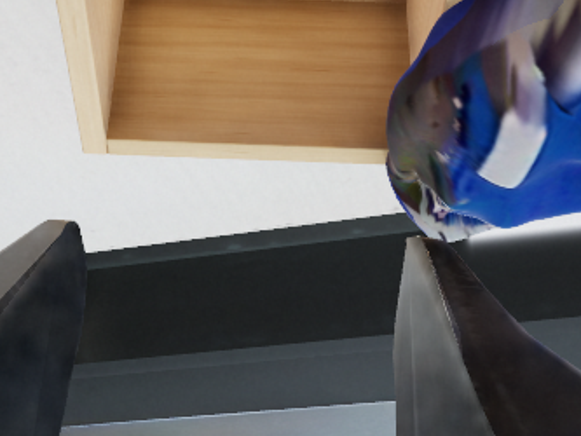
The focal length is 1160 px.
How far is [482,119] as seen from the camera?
233mm

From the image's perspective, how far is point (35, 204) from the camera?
387mm

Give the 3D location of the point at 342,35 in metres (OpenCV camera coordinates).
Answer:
(0.013, -0.046, 0.290)

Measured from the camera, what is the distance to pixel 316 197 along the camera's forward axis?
0.379m

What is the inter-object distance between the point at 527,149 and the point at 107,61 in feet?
0.326

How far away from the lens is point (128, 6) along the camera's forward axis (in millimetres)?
295

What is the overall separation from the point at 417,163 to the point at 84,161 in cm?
14.6

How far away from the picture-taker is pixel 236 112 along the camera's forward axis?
0.901ft

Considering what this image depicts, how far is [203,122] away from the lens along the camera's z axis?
273 mm

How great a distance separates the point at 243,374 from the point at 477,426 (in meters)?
0.394

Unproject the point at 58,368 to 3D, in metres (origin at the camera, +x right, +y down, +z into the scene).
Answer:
(-0.028, 0.018, 0.141)

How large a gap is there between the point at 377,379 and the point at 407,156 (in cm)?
24.6

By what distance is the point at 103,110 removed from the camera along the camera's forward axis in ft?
0.868

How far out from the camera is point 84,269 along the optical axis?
0.500 feet

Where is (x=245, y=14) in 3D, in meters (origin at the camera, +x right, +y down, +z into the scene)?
(-0.012, -0.052, 0.294)

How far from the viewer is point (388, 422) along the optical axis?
0.525 meters
